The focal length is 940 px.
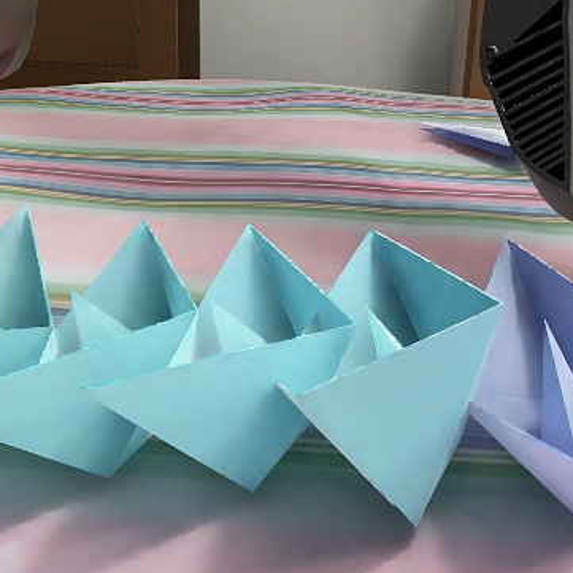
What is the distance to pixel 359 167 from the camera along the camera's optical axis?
377 millimetres

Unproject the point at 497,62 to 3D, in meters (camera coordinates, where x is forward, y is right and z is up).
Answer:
(0.246, 0.055, 0.057)

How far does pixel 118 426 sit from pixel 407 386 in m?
0.046

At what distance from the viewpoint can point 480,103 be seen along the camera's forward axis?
0.534m

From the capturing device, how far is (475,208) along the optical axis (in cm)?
32.2

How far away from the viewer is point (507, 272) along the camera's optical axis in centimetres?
17.4

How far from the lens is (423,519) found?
0.131m

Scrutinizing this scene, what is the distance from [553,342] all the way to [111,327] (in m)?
0.071

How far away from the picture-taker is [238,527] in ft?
0.418

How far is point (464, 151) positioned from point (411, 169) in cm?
4.1

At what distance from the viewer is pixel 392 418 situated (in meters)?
0.114

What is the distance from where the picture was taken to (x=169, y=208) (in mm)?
314

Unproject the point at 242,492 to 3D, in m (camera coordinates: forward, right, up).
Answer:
(0.137, -0.007, -0.030)

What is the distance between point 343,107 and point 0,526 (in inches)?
15.23
